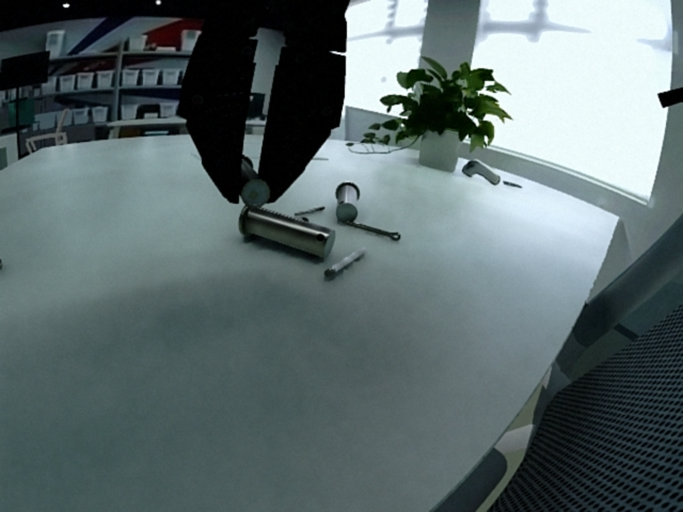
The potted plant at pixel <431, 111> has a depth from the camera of 84.9 cm.
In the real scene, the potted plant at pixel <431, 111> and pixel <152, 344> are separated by 94.8 cm, point to point.
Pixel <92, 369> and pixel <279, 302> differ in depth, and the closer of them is pixel <92, 369>.
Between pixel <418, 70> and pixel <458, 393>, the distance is 96.7 cm.
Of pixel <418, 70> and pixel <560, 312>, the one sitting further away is pixel <418, 70>.
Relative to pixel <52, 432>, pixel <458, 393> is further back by 5.4 cm.
